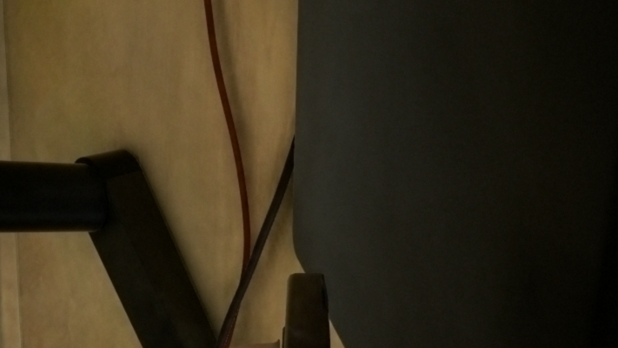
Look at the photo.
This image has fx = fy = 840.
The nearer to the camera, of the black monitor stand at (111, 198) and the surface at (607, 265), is the surface at (607, 265).
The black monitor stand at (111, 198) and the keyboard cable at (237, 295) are 0.11 m apart.
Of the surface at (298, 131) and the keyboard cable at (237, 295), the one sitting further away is the keyboard cable at (237, 295).
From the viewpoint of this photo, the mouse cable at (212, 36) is 0.41 m away.
